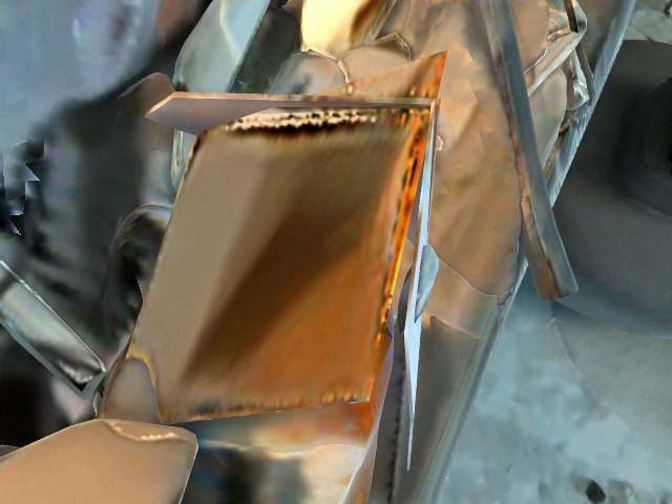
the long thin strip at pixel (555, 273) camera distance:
23 cm.
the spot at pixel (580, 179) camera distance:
81 cm.
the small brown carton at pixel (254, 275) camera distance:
16 cm.
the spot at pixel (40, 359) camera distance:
19 cm.
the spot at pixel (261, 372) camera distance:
16 cm.
